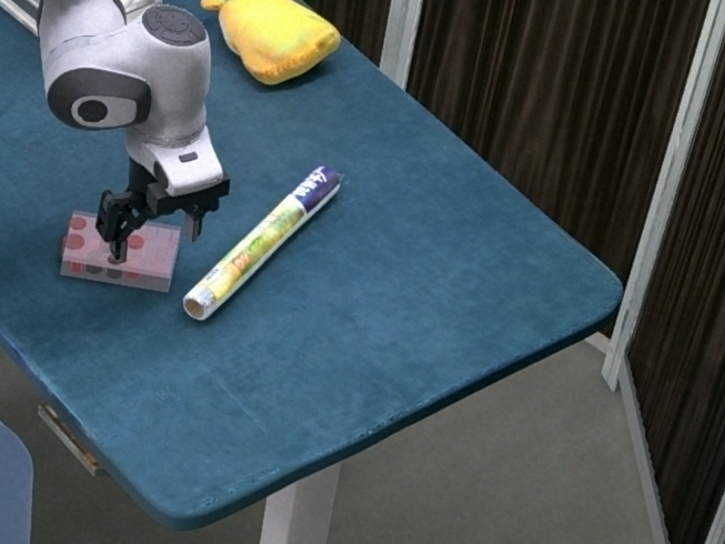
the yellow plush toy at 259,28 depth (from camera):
2.87 m
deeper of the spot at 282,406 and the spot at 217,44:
The spot at 217,44
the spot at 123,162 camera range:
2.75 m
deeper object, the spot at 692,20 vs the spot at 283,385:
The spot at 692,20
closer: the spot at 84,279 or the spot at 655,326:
The spot at 84,279
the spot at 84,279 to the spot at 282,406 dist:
0.30 m
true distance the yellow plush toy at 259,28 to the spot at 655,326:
0.90 m
